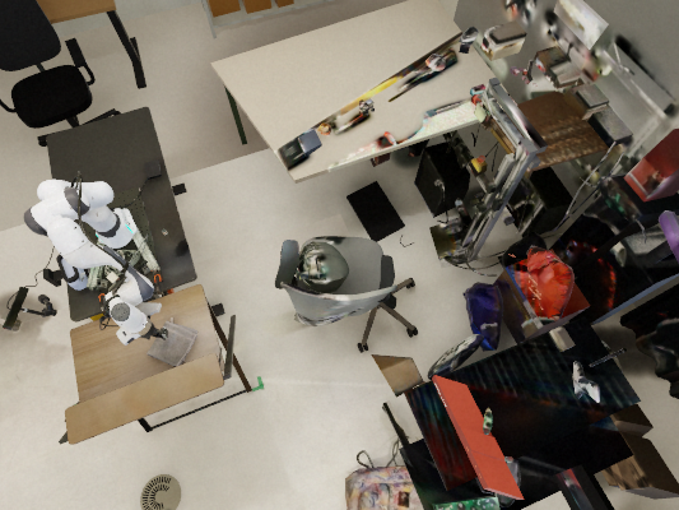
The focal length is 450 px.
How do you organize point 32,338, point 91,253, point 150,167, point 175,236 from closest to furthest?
point 91,253 → point 175,236 → point 150,167 → point 32,338

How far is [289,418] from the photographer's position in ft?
8.461

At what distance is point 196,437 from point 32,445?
36.39 inches

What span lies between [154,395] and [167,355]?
22.2 cm

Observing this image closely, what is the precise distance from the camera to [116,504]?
2.399 m

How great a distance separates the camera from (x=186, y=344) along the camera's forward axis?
2.036 meters

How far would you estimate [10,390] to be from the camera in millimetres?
2667

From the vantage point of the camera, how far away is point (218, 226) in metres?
3.147

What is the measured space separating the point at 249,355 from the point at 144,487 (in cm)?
87.8

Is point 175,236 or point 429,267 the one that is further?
point 429,267

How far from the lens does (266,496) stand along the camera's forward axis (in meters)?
2.407

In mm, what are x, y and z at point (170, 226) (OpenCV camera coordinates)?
(-879, -149, 2327)

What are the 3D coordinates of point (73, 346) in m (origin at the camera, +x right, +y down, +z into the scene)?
(-1.221, 0.418, 2.059)

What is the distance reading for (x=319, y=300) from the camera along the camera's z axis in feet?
6.401

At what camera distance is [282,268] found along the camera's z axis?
2337 mm

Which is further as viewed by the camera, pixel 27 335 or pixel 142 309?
pixel 27 335

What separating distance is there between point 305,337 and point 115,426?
122.4cm
